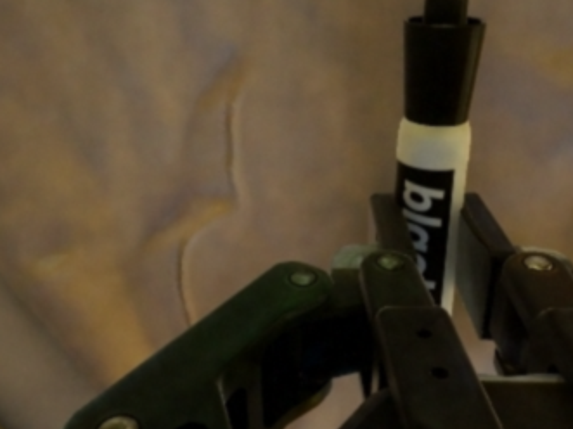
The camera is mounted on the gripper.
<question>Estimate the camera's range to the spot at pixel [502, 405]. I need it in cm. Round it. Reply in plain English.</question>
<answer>The camera sees the spot at pixel [502, 405] at a depth of 9 centimeters.</answer>
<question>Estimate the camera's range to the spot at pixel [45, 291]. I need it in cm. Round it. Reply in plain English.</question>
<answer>The camera sees the spot at pixel [45, 291] at a depth of 20 centimeters.</answer>
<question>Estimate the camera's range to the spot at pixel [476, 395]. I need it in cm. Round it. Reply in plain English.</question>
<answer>The camera sees the spot at pixel [476, 395] at a depth of 8 centimeters.</answer>
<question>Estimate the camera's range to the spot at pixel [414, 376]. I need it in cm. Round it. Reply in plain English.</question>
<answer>The camera sees the spot at pixel [414, 376] at a depth of 9 centimeters.</answer>
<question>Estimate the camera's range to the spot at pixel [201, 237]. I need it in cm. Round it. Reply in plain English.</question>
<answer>The camera sees the spot at pixel [201, 237] at a depth of 20 centimeters.</answer>
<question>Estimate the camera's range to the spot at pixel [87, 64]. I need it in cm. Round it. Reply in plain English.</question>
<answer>The camera sees the spot at pixel [87, 64] at a depth of 18 centimeters.</answer>
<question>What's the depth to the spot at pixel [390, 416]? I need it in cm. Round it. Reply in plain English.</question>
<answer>Seen from the camera, the spot at pixel [390, 416] lies at a depth of 9 centimeters.</answer>
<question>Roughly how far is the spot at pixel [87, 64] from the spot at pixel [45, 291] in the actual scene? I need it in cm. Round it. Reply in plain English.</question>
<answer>The 3D distance between the spot at pixel [87, 64] and the spot at pixel [45, 291] comes to 8 centimeters.</answer>
